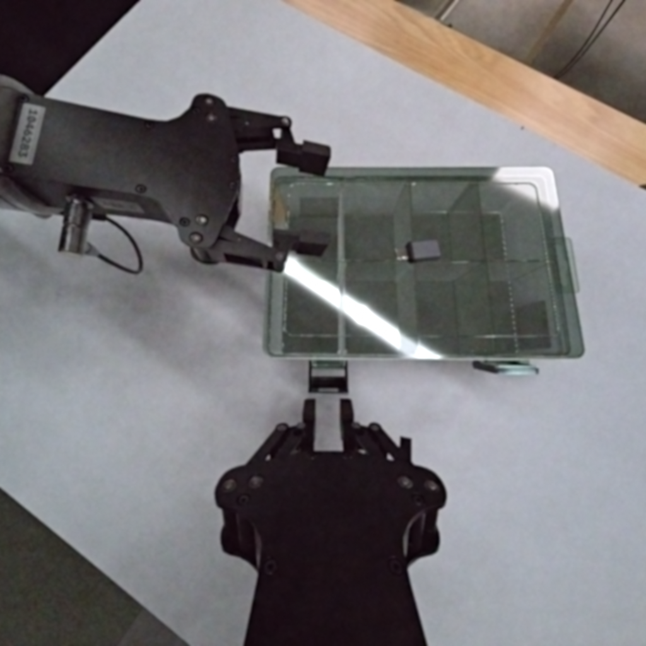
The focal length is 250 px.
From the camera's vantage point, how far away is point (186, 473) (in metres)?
0.187

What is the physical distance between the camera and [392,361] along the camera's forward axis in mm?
199

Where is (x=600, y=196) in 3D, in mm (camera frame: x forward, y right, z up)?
(221, 248, 113)

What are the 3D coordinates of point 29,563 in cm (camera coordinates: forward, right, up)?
(77.7, -92.1, -75.6)

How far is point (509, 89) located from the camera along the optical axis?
0.869 ft

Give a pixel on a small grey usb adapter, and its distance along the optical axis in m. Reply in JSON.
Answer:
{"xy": [412, 254], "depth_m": 0.152}

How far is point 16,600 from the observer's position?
76.1 centimetres

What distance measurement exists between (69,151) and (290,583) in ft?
0.635

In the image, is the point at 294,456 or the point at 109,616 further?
the point at 109,616

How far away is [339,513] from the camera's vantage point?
8.7 centimetres

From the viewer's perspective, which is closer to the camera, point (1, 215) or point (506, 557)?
point (506, 557)

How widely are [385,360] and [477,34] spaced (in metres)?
1.737

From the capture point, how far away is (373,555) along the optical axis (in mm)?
74

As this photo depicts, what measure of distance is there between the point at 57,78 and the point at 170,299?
4.019 feet

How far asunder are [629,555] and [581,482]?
55 mm

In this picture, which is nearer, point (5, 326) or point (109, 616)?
point (5, 326)

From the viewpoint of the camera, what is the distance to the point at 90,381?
0.198m

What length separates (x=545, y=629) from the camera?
170 mm
